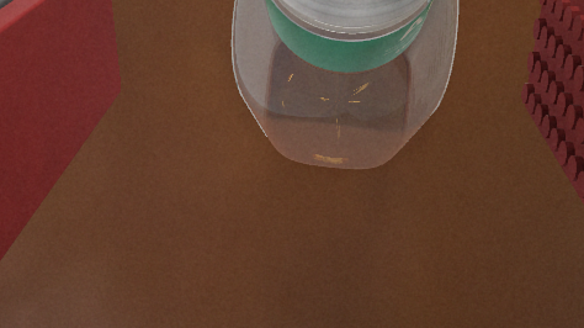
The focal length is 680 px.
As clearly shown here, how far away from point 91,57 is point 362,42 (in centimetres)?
6.6

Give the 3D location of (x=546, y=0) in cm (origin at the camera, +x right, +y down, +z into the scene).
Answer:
(3.6, -2.3, 9.4)

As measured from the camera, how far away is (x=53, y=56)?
81 millimetres

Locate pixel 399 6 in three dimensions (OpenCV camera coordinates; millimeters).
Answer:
(20, -29, 125)

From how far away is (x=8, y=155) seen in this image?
71 millimetres

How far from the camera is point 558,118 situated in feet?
0.297

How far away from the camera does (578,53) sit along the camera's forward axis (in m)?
0.084

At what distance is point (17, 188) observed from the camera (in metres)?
0.074

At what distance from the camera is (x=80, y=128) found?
9.2 cm

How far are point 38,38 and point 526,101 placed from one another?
2.70 inches

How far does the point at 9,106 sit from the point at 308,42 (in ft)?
0.295

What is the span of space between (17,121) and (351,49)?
8.9 cm

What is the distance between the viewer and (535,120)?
97mm

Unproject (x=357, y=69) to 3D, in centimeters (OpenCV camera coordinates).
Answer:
(1.6, -2.3, 16.7)

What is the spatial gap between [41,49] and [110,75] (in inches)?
0.99

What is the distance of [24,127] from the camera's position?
0.074 metres

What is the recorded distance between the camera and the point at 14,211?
0.073 metres
